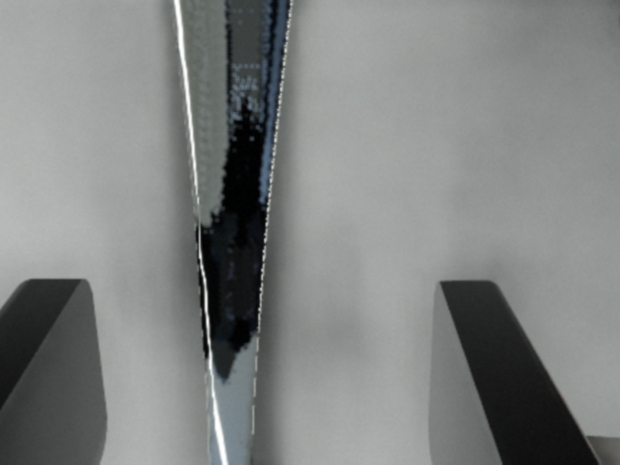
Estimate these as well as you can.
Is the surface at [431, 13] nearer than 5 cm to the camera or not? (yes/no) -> no
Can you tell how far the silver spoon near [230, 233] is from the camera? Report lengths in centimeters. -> 9.4 cm
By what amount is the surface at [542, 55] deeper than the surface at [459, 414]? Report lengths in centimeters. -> 2.1 cm
